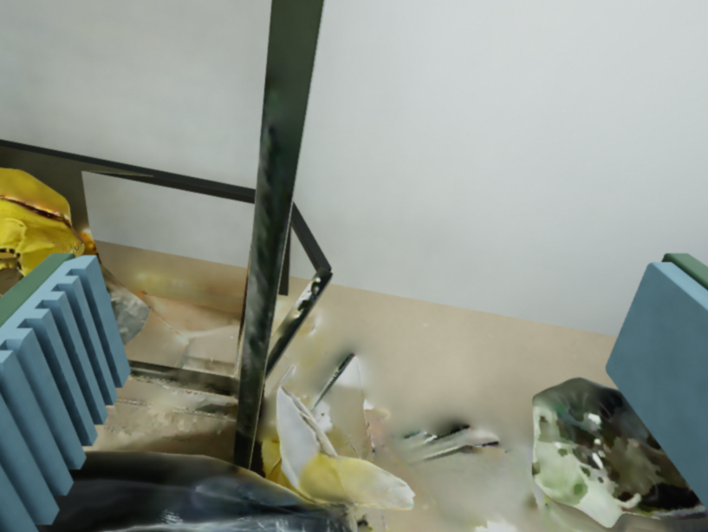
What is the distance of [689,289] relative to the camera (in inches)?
2.63

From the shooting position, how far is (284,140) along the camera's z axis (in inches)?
11.36

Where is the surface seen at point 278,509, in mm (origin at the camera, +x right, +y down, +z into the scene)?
(-73, 235, 440)

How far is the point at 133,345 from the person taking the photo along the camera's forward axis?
0.972 metres

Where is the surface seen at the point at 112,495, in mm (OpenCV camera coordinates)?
(-238, 225, 438)

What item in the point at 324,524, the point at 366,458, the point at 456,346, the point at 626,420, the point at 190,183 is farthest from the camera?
the point at 456,346

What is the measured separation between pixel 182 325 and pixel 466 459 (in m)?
0.683

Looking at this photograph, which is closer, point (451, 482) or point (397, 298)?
point (451, 482)

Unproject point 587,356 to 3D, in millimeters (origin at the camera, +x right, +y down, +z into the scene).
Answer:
(594, 231, 1213)

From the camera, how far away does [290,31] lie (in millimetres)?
243

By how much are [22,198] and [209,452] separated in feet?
1.817

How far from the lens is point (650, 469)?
0.713m

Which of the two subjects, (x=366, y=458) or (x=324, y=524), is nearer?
(x=324, y=524)

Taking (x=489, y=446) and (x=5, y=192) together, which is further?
(x=489, y=446)

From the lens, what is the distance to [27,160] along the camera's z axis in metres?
0.798

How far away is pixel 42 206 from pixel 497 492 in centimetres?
97.1

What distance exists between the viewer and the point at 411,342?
112.6cm

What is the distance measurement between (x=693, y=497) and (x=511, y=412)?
0.380 m

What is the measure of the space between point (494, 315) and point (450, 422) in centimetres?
33.5

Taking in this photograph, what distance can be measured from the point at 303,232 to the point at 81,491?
0.520m

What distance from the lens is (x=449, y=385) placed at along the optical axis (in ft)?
3.534

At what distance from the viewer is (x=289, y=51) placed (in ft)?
0.820

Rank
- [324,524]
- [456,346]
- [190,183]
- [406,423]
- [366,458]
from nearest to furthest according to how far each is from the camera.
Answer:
[324,524] < [190,183] < [366,458] < [406,423] < [456,346]
